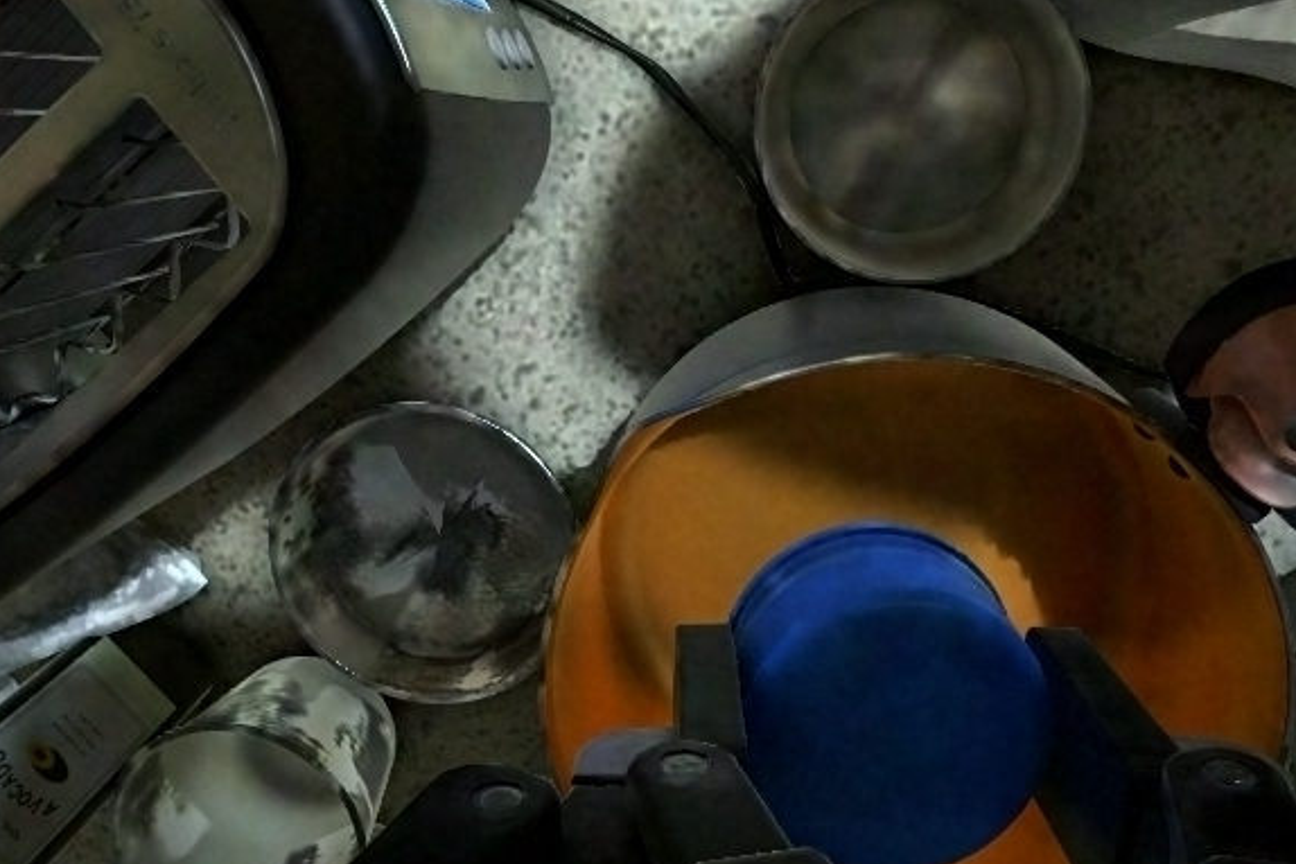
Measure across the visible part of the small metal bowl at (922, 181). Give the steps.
True span ≈ 11.3 cm
Edge pixels: (754, 130), (1087, 130)
Span in the image = 1087 - 754 = 333 px
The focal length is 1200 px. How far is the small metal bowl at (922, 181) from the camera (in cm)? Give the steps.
Distance from the camera = focal length * true span / span in the image = 1200 * 11.3 / 333 = 40.7 cm
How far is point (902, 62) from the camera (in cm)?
43.8
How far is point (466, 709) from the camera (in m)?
0.531
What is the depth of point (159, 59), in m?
0.275
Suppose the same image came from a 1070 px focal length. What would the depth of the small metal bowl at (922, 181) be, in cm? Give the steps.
Distance from the camera = focal length * true span / span in the image = 1070 * 11.3 / 333 = 36.3 cm
